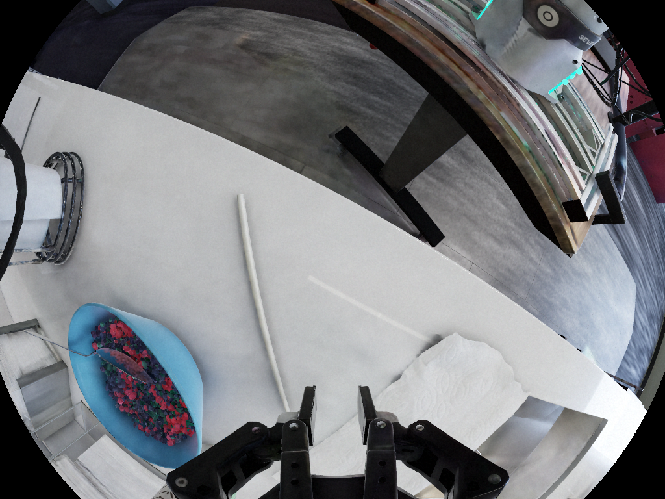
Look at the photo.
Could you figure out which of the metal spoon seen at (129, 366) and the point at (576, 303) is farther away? the point at (576, 303)
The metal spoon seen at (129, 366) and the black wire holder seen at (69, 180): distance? ~25 cm
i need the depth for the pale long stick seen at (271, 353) ~19 cm
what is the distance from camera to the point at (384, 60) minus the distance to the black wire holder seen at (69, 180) ~89 cm
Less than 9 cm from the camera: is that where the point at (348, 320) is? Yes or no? no
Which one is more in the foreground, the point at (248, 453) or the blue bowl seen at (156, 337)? the point at (248, 453)
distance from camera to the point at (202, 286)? ~20 cm
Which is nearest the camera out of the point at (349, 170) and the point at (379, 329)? the point at (379, 329)
